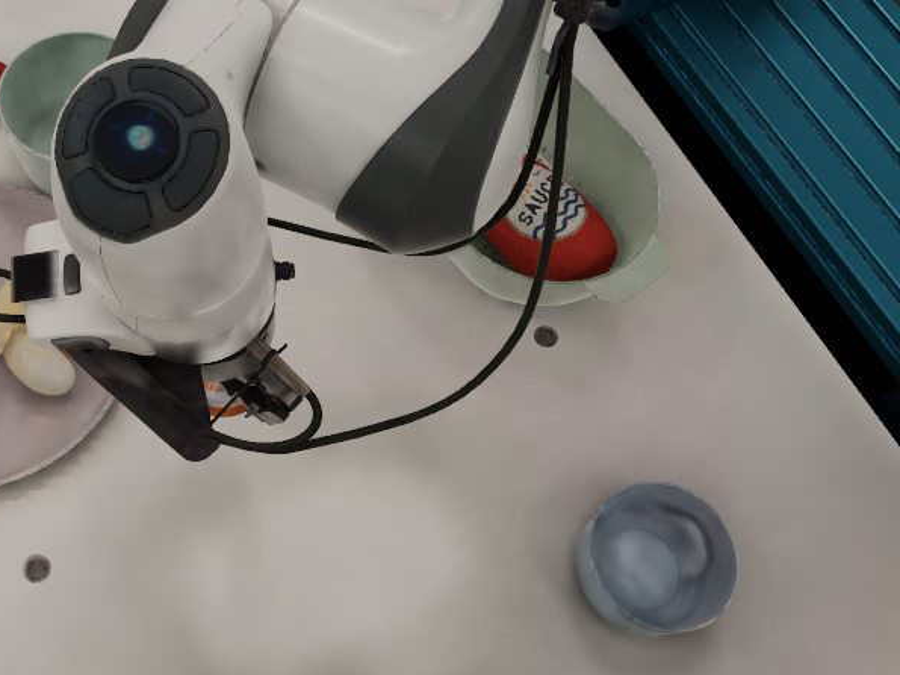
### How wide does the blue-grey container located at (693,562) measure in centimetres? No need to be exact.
Approx. 11 centimetres

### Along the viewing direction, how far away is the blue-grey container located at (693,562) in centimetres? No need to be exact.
Approx. 88 centimetres

